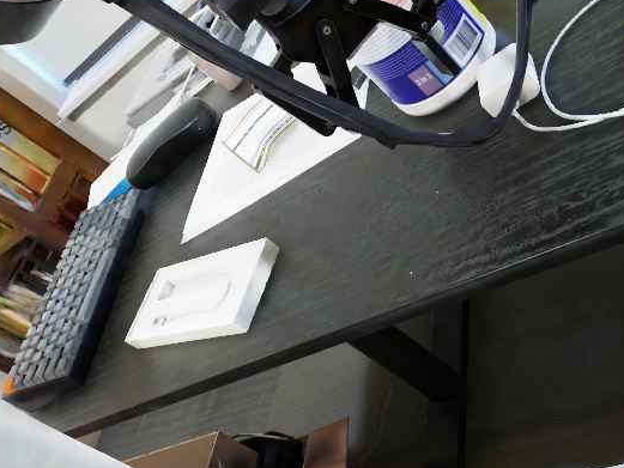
Prompt: Range to the striped scorecard seen at [252, 139]? (in centimetres) Format: JSON
Response: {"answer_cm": 88.5}

Prompt: The surface at [355, 36] closer than 27 centimetres to the lens? Format: JSON
Response: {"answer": false}

Prompt: In this picture, how far from the camera is the grey keyboard seen at [64, 336]? (in centimetres) Format: JSON
Response: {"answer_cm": 91.0}

Prompt: Is the surface at [95, 81] nearer to the camera than the black glasses case seen at [175, 147], or the other way round? Format: JSON
Response: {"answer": "black glasses case seen at [175, 147]"}

Prompt: Report the depth value at the white box seen at [200, 291]. (in centimetres) Format: JSON
Response: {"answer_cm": 75.3}

Prompt: Can you measure the striped scorecard seen at [252, 139] to the grey keyboard seen at [64, 336]? (in centimetres) Format: JSON
Response: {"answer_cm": 33.2}

